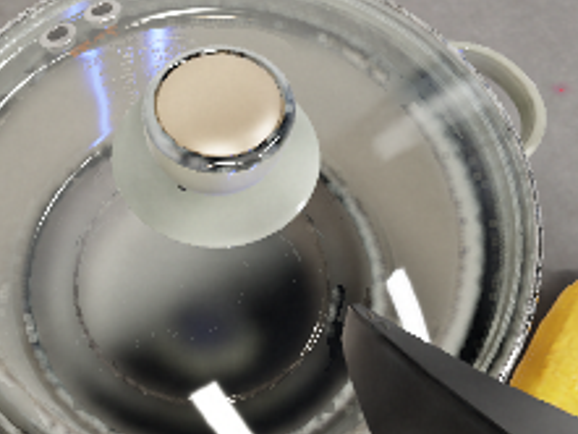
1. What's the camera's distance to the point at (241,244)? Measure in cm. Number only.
18.6
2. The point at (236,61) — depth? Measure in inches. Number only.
7.2
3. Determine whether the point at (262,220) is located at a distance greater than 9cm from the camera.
Yep.
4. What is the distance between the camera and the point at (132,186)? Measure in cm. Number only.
18.7
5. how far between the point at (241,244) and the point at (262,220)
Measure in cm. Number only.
1.0
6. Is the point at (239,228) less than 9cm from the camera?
Nope.
